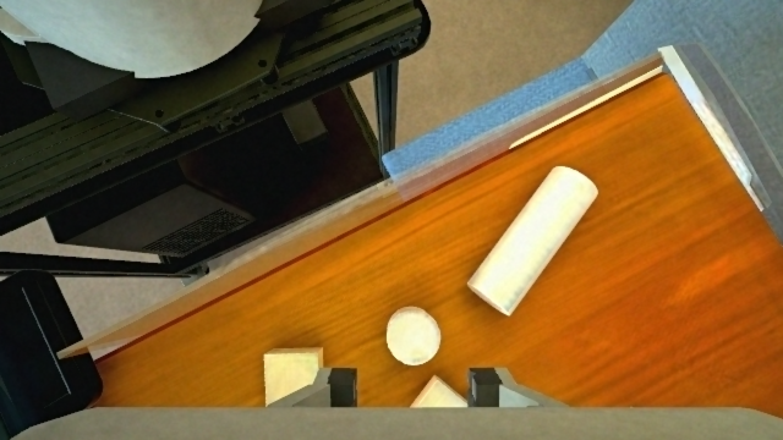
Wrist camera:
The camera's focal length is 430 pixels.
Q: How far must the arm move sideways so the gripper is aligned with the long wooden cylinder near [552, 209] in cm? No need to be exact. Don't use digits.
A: Right: eight centimetres
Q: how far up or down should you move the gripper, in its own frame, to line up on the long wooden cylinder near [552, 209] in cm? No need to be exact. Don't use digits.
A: Up: six centimetres
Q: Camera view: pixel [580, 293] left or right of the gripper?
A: Right
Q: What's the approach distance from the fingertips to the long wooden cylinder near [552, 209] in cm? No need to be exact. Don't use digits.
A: Eight centimetres
